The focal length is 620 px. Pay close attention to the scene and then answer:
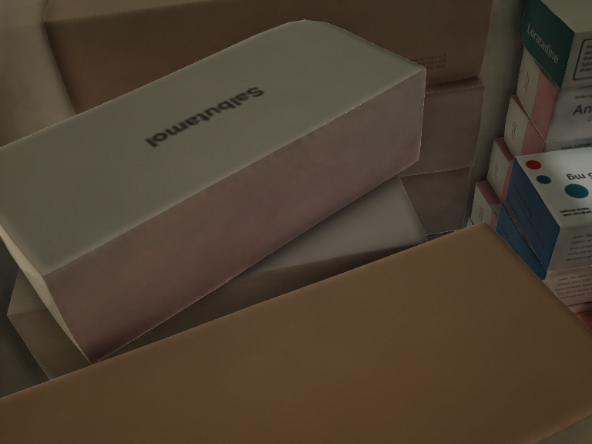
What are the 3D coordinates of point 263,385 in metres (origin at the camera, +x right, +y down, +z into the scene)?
(-0.007, 0.037, 0.141)

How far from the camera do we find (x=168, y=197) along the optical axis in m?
0.15

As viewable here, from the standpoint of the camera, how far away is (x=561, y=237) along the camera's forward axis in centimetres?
33.5

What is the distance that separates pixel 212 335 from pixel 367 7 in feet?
0.62

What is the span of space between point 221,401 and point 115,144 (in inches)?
3.00

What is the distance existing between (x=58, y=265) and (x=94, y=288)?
1.2cm

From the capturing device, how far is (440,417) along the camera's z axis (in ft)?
0.43

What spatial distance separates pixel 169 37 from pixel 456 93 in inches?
5.66

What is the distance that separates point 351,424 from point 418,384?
0.02 m

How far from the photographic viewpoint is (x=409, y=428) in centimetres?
13.0

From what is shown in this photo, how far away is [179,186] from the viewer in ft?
0.50

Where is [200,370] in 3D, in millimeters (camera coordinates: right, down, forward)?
(-22, 35, 145)

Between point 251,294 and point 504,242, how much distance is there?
0.241 feet

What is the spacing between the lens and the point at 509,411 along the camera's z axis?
0.432ft

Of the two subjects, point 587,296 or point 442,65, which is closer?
point 442,65

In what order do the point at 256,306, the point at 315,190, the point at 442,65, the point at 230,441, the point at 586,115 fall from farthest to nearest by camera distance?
the point at 586,115 → the point at 442,65 → the point at 315,190 → the point at 256,306 → the point at 230,441

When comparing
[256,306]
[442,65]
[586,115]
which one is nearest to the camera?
[256,306]

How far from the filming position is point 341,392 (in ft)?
0.45

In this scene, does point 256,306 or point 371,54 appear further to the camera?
point 371,54

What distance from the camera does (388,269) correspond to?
6.44 inches

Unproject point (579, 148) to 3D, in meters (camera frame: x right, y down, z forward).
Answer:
(0.173, -0.045, 0.379)

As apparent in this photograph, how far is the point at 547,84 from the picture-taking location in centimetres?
36.0

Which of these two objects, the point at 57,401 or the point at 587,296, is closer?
the point at 57,401
